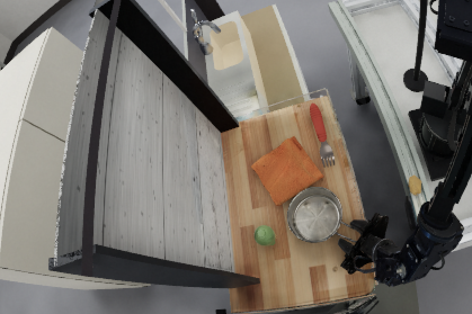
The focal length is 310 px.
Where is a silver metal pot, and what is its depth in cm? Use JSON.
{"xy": [323, 206], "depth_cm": 51.6}
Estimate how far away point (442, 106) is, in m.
0.355
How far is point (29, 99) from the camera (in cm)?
84.4
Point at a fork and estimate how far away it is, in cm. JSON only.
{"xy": [322, 135], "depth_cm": 54.8}
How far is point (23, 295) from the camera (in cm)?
162.8
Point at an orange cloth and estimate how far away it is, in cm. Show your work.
Location: (273, 171)
Edges: (263, 185), (308, 155)
Span in the image = √((308 − 263)² + (185 − 155)²) = 54 px
Physical span ≈ 10.2 cm
Distance from the camera = focal length × physical span ÷ span in the image = 310 × 10.2 ÷ 54 = 58.6 cm
